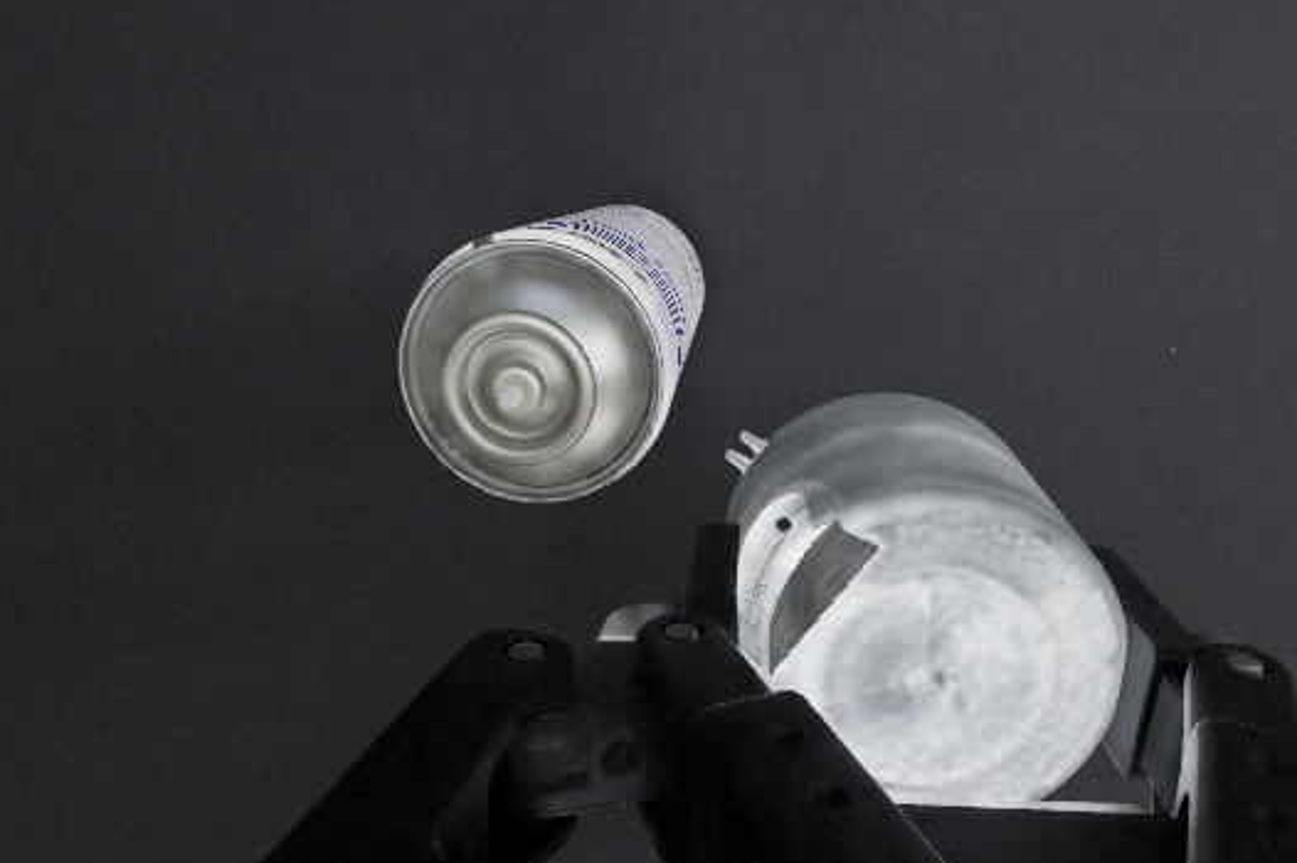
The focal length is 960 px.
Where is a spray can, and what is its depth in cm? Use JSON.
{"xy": [607, 321], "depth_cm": 19.7}
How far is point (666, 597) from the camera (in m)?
0.41
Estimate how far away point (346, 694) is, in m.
0.42
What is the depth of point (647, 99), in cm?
34.1
